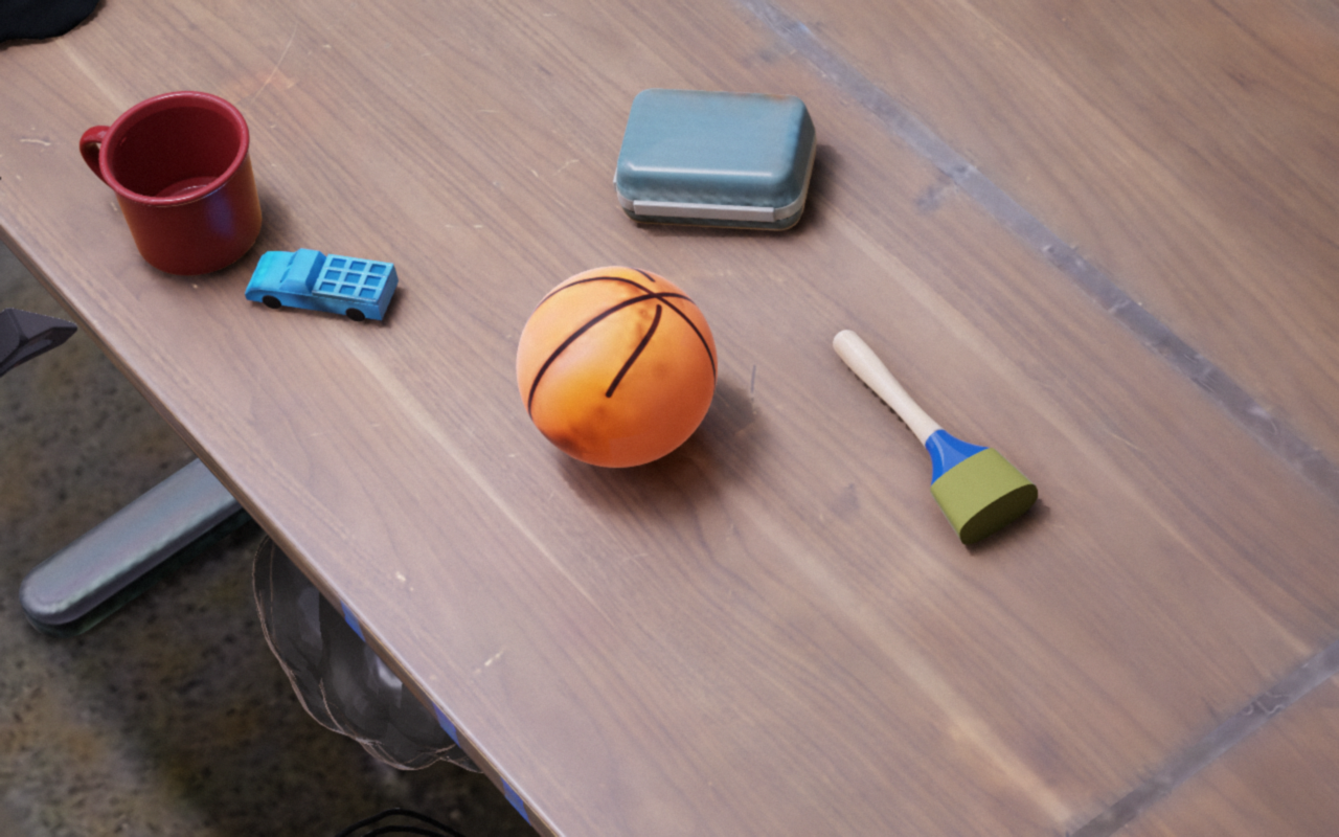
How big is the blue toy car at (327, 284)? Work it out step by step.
Real span: about 8.9 cm
Edges: (253, 273), (393, 294)
Span in the image = sqrt((393 - 253)^2 + (294 - 273)^2) = 142 px
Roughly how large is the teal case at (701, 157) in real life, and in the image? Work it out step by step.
Real span: about 11.9 cm
Edges: (619, 153), (813, 164)
Span in the image = sqrt((813 - 619)^2 + (164 - 153)^2) = 194 px
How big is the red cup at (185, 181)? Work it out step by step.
Real span: about 11.3 cm
Edges: (144, 100), (228, 264)
Span in the image = sqrt((228 - 144)^2 + (264 - 100)^2) = 184 px
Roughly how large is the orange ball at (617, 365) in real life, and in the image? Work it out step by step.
Real span: about 11.7 cm
Edges: (617, 265), (617, 467)
Span in the image = 467 - 265 = 202 px
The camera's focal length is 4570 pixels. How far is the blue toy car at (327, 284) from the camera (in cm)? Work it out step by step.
Distance = focal length * real span / span in the image = 4570 * 8.9 / 142 = 286.4 cm
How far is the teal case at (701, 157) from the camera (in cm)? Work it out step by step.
Distance = focal length * real span / span in the image = 4570 * 11.9 / 194 = 280.3 cm
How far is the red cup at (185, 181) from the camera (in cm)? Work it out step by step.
Distance = focal length * real span / span in the image = 4570 * 11.3 / 184 = 280.7 cm
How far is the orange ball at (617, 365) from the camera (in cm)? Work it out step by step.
Distance = focal length * real span / span in the image = 4570 * 11.7 / 202 = 264.7 cm
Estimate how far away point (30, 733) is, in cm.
371.7
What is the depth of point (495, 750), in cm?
256.7
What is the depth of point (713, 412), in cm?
270.3
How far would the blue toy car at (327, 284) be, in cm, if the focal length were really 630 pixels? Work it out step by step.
Distance = focal length * real span / span in the image = 630 * 8.9 / 142 = 39.5 cm
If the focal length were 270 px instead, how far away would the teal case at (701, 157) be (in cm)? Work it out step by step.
Distance = focal length * real span / span in the image = 270 * 11.9 / 194 = 16.6 cm
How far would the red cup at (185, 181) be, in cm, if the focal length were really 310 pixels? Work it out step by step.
Distance = focal length * real span / span in the image = 310 * 11.3 / 184 = 19.0 cm
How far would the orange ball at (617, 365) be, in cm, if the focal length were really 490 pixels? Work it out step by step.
Distance = focal length * real span / span in the image = 490 * 11.7 / 202 = 28.4 cm
